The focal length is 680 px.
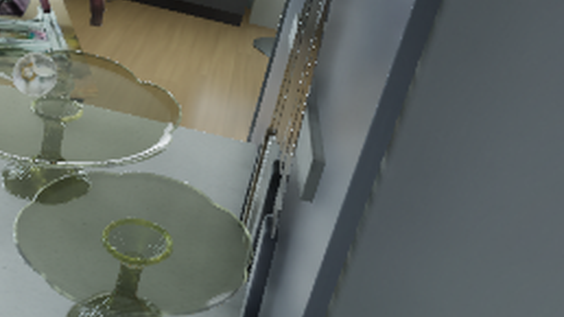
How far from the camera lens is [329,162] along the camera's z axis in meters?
0.479

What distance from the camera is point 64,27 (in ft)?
5.857

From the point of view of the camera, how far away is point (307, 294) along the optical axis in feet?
1.483

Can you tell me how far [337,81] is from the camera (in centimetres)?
51.6

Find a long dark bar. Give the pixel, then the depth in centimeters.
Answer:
[269, 241], 58.8 centimeters

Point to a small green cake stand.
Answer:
(130, 265)

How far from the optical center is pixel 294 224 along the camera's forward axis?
0.564 metres

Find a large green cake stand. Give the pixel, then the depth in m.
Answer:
(38, 132), 0.742 m

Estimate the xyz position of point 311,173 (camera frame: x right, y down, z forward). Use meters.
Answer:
(0.021, 0.010, 0.494)

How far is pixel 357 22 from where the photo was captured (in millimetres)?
492

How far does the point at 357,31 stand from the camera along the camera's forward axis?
0.485 m

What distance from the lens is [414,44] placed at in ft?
1.197
